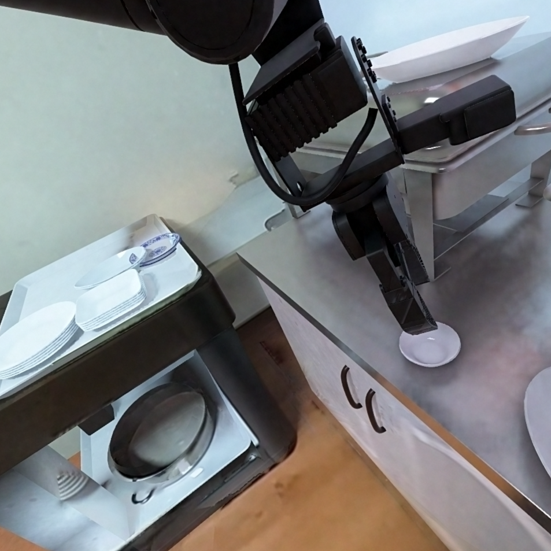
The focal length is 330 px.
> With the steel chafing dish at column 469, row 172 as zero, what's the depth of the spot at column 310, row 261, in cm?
26.7 cm
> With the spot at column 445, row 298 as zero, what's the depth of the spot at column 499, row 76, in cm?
-9.2 cm
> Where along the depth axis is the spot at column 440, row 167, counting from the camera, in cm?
35.3 cm
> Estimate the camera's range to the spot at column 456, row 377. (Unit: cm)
36.1 cm
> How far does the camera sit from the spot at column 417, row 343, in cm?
41.1 cm
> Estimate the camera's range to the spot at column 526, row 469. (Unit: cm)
27.1 cm
